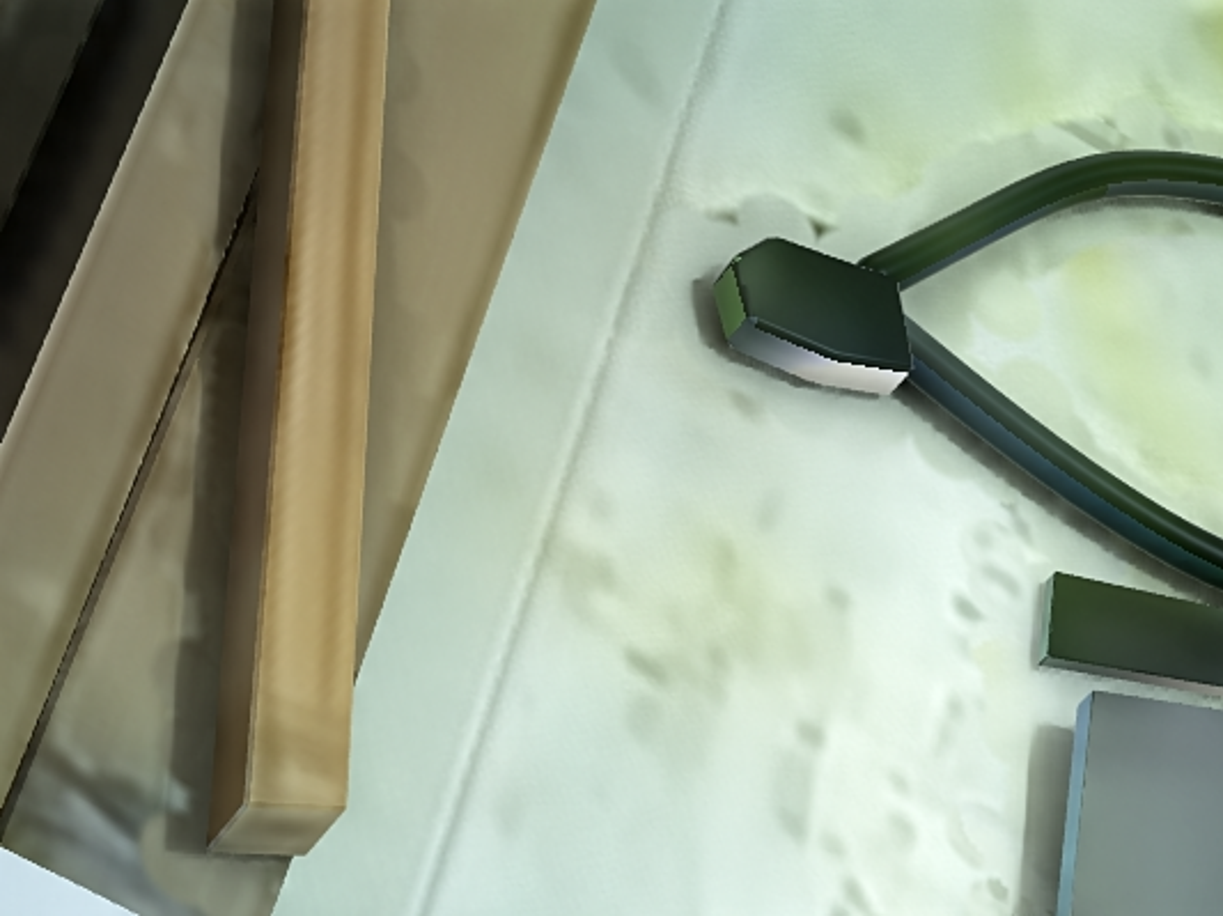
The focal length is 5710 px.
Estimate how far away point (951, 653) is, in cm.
83.4
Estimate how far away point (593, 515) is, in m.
0.81
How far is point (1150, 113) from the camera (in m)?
0.92
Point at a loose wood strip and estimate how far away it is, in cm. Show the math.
Position in the image: (326, 226)
Edge pixels: (241, 420), (366, 430)
Apparent span = sqrt((366 - 241)**2 + (430 - 420)**2) = 125 px
Real span ~ 1.6 cm
Distance = focal length * real span / apparent span = 5710 * 1.6 / 125 = 73.1 cm
